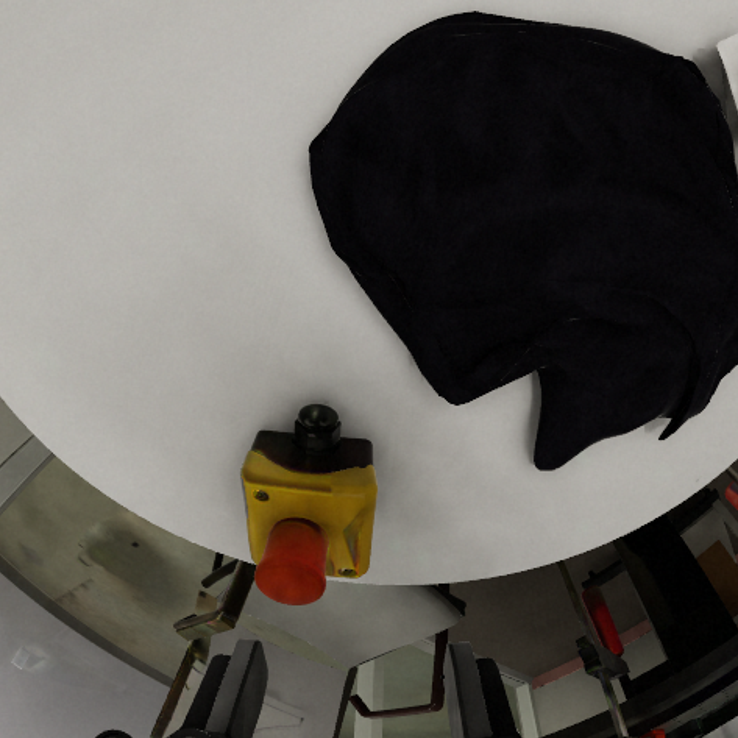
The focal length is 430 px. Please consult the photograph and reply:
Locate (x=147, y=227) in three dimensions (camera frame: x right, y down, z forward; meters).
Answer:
(-0.130, -0.081, 0.216)

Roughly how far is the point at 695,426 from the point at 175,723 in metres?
0.96

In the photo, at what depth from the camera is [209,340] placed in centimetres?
24.5

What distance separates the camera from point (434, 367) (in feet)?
0.73

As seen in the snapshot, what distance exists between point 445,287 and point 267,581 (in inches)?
6.79

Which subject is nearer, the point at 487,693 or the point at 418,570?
the point at 487,693

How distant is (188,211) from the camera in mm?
212

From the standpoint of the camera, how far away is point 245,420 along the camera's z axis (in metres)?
0.27

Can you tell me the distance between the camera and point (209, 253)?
0.22m

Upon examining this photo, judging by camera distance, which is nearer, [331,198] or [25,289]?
[331,198]

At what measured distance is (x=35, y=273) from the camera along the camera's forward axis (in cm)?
22.8

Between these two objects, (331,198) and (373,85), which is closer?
(373,85)

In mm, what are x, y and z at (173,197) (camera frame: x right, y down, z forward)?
(-110, -95, 209)

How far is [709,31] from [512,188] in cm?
19.4

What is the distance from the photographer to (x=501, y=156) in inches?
6.87

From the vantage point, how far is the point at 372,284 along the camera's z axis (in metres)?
0.22

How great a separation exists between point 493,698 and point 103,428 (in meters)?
0.30
